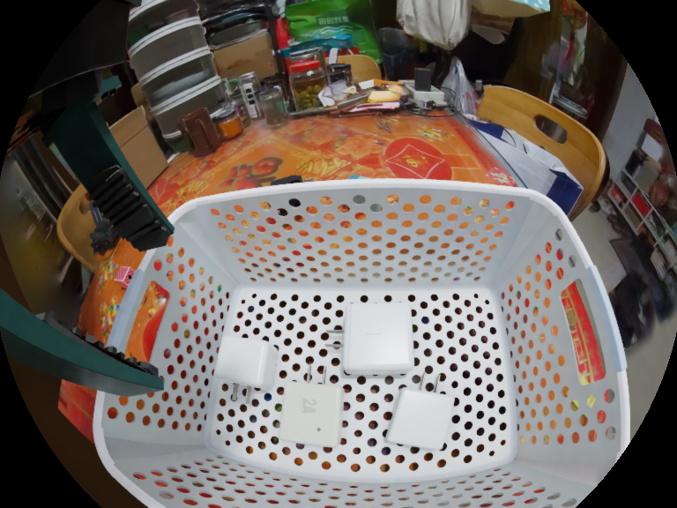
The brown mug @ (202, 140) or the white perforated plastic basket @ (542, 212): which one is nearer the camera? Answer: white perforated plastic basket
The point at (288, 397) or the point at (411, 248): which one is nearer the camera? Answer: point at (288, 397)
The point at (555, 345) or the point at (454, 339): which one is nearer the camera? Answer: point at (555, 345)
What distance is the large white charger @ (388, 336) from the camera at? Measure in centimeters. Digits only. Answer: 17.3
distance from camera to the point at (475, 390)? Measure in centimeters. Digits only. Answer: 15.6
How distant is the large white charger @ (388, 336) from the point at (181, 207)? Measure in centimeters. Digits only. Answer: 19.5
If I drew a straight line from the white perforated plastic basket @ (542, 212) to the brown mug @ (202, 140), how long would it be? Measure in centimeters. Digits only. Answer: 67.8
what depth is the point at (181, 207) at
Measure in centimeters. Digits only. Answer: 16.4
